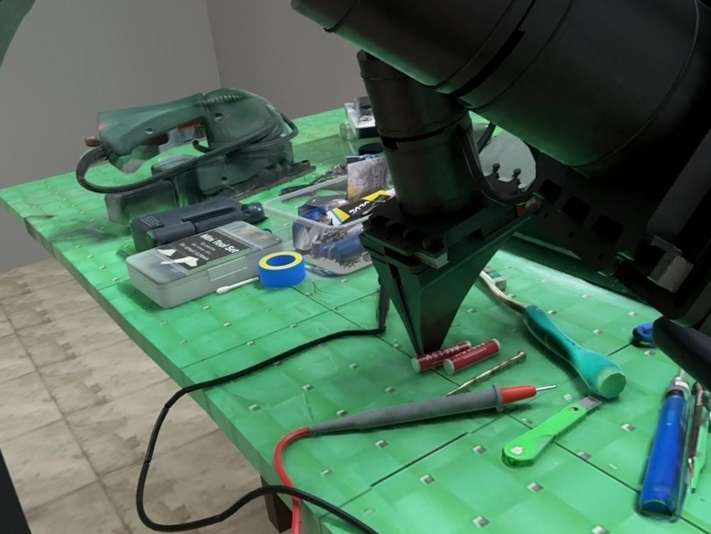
is the mini tool set box near (224, 248) behind the grey multimeter probe near (425, 411) depth-wise
(A) No
(B) Yes
B
the depth at the point at (146, 264)?
(A) 1.258 meters
(B) 0.679 meters
B
Is it the point at (218, 205) or the point at (702, 116) that's farther from the camera?
(A) the point at (218, 205)
(B) the point at (702, 116)
A
which of the point at (407, 258) and the point at (184, 275) does the camera see from farther away
(A) the point at (184, 275)
(B) the point at (407, 258)
A
How far is the point at (398, 158) from where the picture was taken?
(A) 0.965 meters
(B) 2.041 meters
(C) 4.318 meters
(D) 0.456 meters
D
What is the direct line distance between the grey multimeter probe near (425, 411) and the mini tool set box near (224, 248)?
(A) 0.473 meters
(B) 0.311 meters
(C) 0.205 meters
(D) 0.718 meters
B
